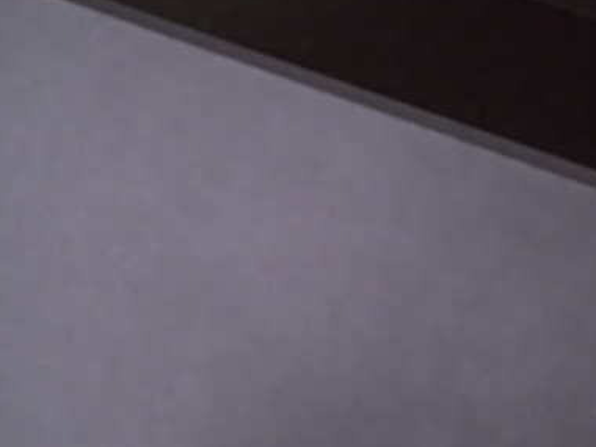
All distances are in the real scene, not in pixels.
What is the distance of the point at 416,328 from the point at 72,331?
0.117 feet

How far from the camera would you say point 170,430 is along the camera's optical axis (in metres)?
0.124

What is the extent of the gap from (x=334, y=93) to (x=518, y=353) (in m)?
0.031

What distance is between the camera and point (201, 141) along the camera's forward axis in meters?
0.119

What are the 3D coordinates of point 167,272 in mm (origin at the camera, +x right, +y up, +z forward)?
(-13, -5, 121)

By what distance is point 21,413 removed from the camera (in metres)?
0.127

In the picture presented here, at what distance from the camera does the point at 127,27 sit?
0.119 metres

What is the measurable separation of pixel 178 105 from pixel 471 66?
2.063 ft

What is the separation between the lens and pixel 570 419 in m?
0.116

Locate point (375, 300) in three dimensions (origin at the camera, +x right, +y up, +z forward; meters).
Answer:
(0.008, -0.008, 0.118)

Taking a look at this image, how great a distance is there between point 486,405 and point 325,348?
17mm

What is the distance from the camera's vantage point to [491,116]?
733 mm

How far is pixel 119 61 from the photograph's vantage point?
0.119m

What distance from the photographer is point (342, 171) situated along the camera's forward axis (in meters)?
0.117

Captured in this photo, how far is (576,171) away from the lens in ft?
0.402

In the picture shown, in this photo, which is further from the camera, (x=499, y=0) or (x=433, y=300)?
(x=499, y=0)

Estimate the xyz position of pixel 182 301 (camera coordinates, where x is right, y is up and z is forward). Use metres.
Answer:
(-0.012, -0.008, 0.122)

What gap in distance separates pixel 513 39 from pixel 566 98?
0.154 ft

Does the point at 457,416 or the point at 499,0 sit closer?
the point at 457,416

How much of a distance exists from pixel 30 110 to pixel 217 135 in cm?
2.0

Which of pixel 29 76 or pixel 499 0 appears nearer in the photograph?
pixel 29 76
